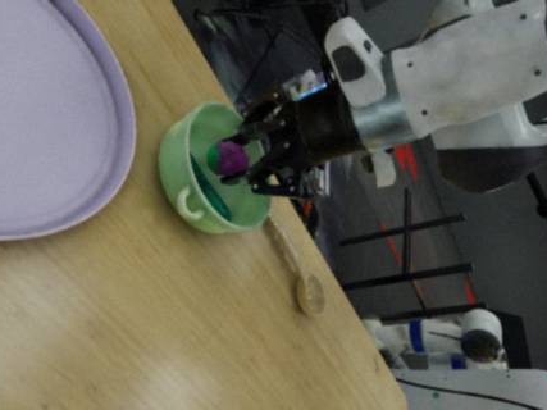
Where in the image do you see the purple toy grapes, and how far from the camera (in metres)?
(222, 162), 0.452 metres

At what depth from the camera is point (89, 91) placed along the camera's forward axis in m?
0.38

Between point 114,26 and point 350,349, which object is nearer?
point 114,26

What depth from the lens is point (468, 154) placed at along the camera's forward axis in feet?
1.30

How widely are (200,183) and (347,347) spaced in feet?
1.50

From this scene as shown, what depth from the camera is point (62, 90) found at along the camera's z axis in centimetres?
35.2

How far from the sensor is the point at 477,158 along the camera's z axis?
39.2cm

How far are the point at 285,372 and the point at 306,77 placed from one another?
0.62 metres

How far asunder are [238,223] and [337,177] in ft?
2.17

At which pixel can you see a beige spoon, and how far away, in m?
(310, 294), 0.638 m

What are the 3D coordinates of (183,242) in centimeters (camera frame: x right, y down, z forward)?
(-9.8, 4.2, 43.3)

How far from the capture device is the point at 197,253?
44.8cm

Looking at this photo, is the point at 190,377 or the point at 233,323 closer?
the point at 190,377

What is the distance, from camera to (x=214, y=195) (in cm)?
45.4

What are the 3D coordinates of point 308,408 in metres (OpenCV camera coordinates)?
(0.050, 0.292, 0.557)

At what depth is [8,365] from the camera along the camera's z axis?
0.27 meters

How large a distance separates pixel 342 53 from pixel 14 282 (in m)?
0.31

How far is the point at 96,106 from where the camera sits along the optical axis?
37.8 cm

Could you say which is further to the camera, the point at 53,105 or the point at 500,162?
the point at 500,162
